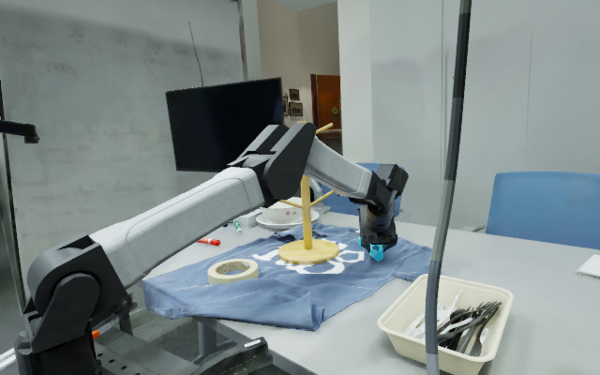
Which is at a greater distance from the camera, the wooden mug tree at pixel (289, 253) or the masking tape at pixel (249, 268)? wooden mug tree
please estimate depth for the spot at (309, 320)
Answer in m. 0.551
Is the spot at (178, 210) more in the foreground than the spot at (342, 193)? (Y/N) Y
Is the spot at (24, 10) more distant from the camera than 3m? (Y/N) N
